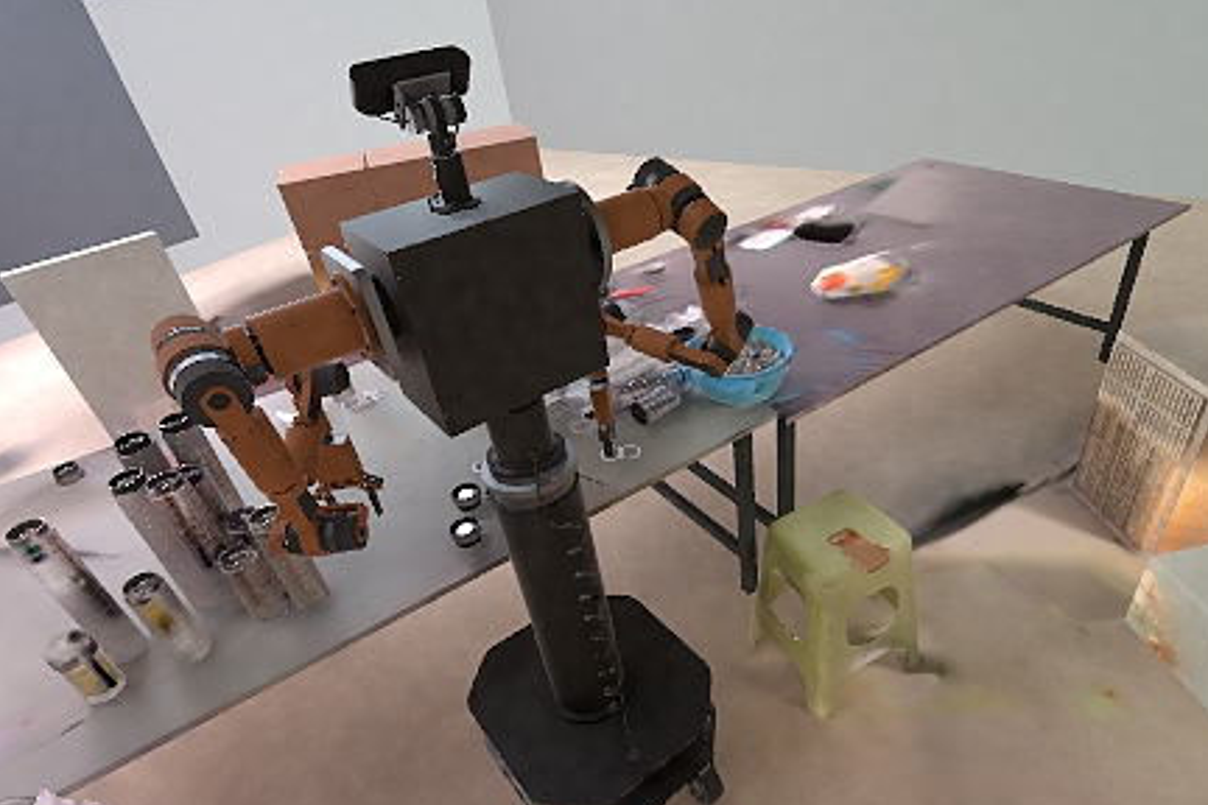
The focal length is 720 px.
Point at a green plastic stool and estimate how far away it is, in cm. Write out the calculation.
Location: (812, 560)
Opposite edges: (786, 517), (872, 660)
Apparent size = √((872 − 786)² + (660 − 517)²) = 167 px
True size ≈ 44.1 cm
Depth = focal length × true size / apparent size = 720 × 44.1 / 167 = 190.1 cm
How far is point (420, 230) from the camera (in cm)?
90.7
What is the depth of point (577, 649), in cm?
141.6
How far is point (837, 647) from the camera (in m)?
1.81
